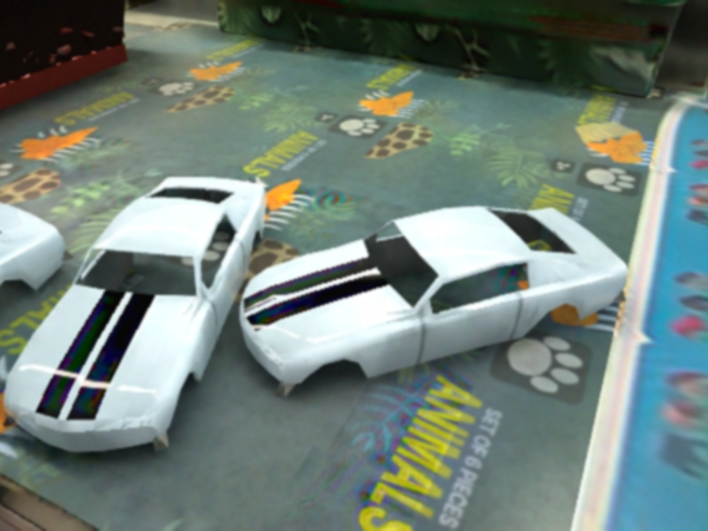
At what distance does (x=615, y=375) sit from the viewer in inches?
7.66

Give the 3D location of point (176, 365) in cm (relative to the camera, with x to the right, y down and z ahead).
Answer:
(-5.1, 2.8, 16.9)

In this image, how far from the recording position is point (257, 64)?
456 mm

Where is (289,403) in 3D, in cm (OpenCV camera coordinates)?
(-2.0, 4.2, 18.1)

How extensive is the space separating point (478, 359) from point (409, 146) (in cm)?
16.8

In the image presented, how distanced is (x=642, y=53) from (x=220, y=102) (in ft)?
0.89

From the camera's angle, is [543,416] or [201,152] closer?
[543,416]

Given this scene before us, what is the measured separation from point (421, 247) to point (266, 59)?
32.3 cm

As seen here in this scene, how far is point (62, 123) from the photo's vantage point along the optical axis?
356 millimetres

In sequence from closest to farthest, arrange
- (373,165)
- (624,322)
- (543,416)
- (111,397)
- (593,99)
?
(111,397) < (543,416) < (624,322) < (373,165) < (593,99)

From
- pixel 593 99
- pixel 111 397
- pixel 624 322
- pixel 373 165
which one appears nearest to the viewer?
pixel 111 397

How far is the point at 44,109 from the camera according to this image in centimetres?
37.4

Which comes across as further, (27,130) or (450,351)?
(27,130)

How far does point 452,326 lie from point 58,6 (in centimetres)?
34.0

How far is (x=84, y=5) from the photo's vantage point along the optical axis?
392 millimetres

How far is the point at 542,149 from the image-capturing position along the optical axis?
33.5 centimetres

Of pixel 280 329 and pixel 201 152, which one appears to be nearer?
pixel 280 329

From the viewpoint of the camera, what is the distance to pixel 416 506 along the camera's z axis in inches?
6.08

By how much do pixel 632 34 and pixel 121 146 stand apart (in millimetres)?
320

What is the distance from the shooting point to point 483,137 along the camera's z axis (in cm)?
34.7

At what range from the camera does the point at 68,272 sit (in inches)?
9.18

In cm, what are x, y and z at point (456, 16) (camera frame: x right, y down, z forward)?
(7.2, -17.6, 42.8)

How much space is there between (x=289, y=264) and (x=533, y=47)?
293 millimetres
